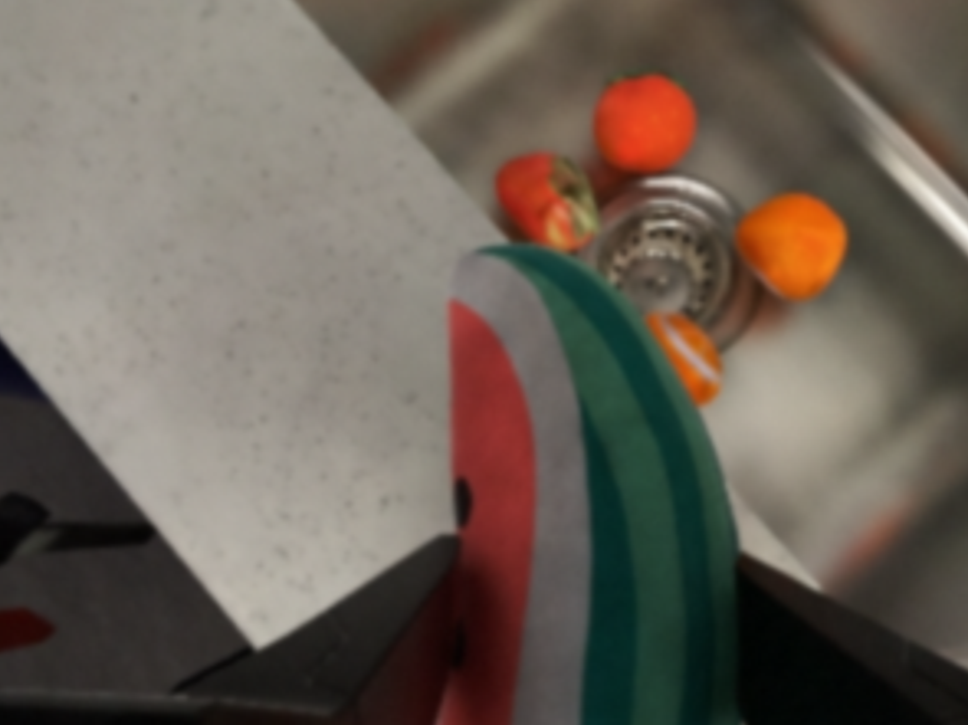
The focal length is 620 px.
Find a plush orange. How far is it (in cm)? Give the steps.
Location: (812, 241)
Edges: (757, 206), (829, 278)
Span in the image = √((829 − 757)² + (278 − 206)²) = 102 px
Real span ≈ 5.4 cm
Distance = focal length × real span / span in the image = 620 × 5.4 / 102 = 32.8 cm
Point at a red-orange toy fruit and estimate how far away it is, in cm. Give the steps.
Location: (562, 214)
Edges: (512, 220), (587, 182)
Span in the image = √((587 − 512)² + (220 − 182)²) = 84 px
Real span ≈ 4.7 cm
Distance = focal length × real span / span in the image = 620 × 4.7 / 84 = 34.7 cm
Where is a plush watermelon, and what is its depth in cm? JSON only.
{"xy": [592, 549], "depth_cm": 8.4}
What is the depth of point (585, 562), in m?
0.083
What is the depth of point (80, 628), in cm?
101.7
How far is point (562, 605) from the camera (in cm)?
8.3
